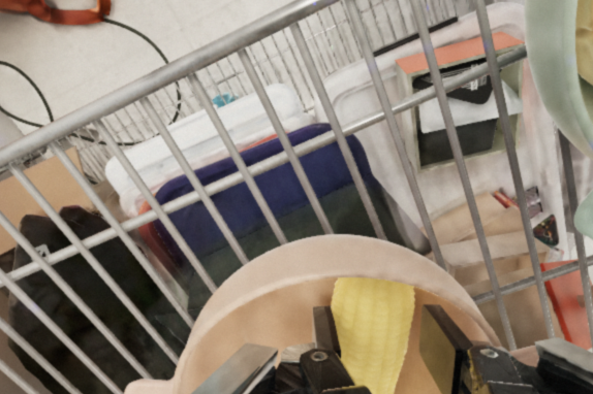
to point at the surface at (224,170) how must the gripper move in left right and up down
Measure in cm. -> left 12.2, then up 3.0
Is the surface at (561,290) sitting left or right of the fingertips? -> right
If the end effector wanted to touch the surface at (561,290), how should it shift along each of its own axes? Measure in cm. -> right 22.6, then down 7.3, then forward 21.9
